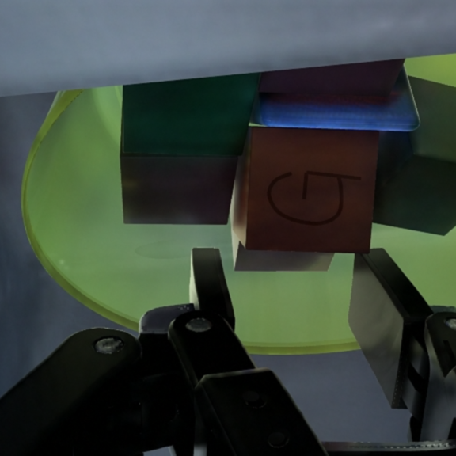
How far must I translate sideways so my jaws align with the surface at (x=298, y=359)?
=> Right 1.1 centimetres.
find the forward offset of the surface at (x=378, y=425) from the fingertips along the approach axis
=> 0.8 centimetres.
How far is the surface at (x=298, y=359) from me, looking through this camera?
=> 21.2 centimetres.
How far left or right of the fingertips is the surface at (x=378, y=425)?
=> Right 3.2 centimetres.
